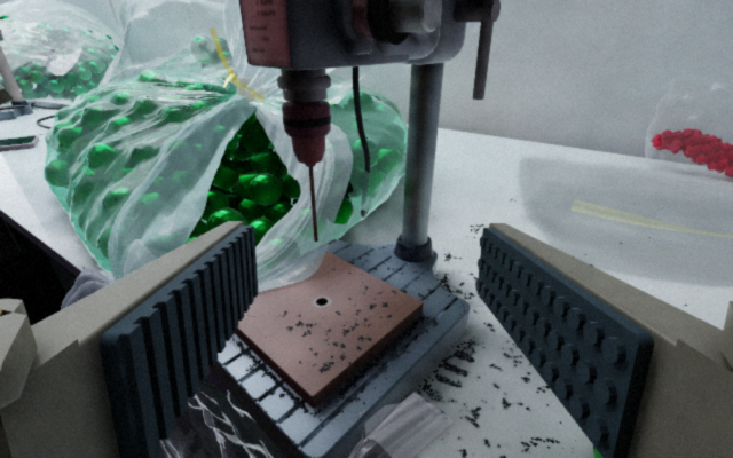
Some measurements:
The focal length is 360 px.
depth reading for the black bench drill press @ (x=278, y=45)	0.171m
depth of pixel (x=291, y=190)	0.430m
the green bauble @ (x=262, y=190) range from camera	0.410m
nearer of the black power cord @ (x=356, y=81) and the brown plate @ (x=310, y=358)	The brown plate
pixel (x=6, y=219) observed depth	0.497m
